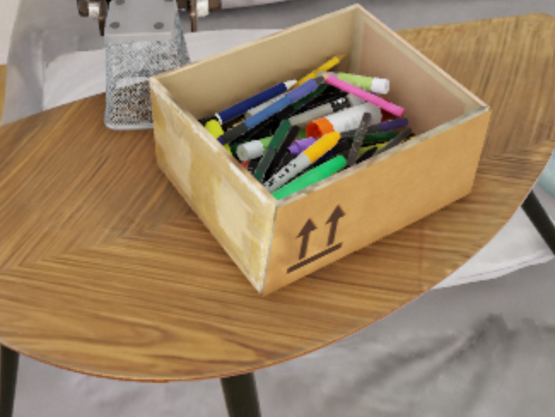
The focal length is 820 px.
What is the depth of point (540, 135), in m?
0.83
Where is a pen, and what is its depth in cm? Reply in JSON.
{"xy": [262, 166], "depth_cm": 72.2}
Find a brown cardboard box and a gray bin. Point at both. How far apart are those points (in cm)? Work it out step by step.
Brown cardboard box: pixel (395, 175), depth ~ 68.5 cm
Gray bin: pixel (123, 16), depth ~ 82.8 cm
Gap in the image plane ~ 28.8 cm
Depth gap = 82.8 - 68.5 = 14.3 cm
Distance = sqrt(gap in the image plane**2 + depth gap**2) = sqrt(28.8**2 + 14.3**2) = 32.2 cm
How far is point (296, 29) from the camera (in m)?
0.81
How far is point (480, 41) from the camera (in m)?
0.96
